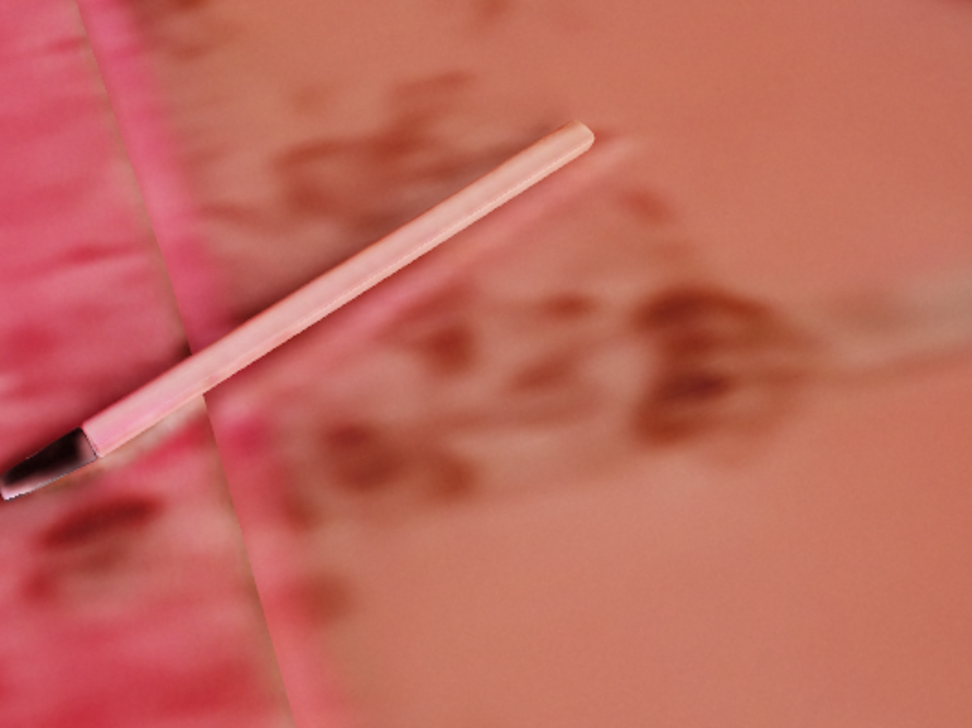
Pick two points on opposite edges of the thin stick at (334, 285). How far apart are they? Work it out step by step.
Actual size: about 15.7 cm
Opposite edges: (1, 496), (587, 127)
Size in pixels = sqrt((587 - 1)^2 + (496 - 127)^2) = 693 px
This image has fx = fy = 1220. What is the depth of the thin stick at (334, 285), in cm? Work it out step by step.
Depth = focal length * actual size / size in pixels = 1220 * 15.7 / 693 = 27.6 cm
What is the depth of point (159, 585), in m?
0.237
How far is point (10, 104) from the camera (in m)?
0.305
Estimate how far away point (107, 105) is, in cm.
30.3
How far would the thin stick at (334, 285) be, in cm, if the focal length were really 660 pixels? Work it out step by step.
Depth = focal length * actual size / size in pixels = 660 * 15.7 / 693 = 15.0 cm
